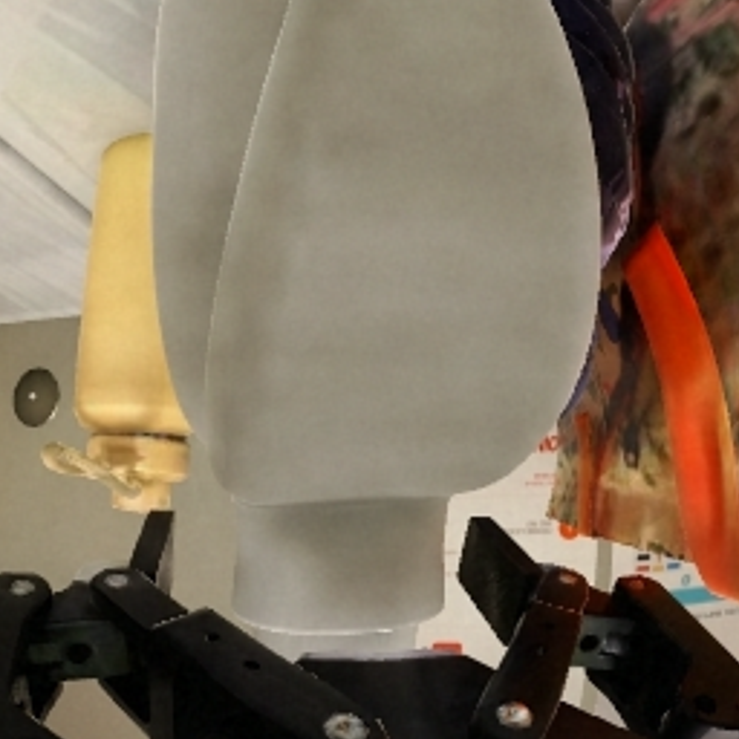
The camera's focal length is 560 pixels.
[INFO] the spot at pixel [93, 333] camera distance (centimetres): 31.3
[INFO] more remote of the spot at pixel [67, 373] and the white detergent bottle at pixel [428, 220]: spot at pixel [67, 373]
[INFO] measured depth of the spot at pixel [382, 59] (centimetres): 6.5
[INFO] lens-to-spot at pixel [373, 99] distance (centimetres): 6.6
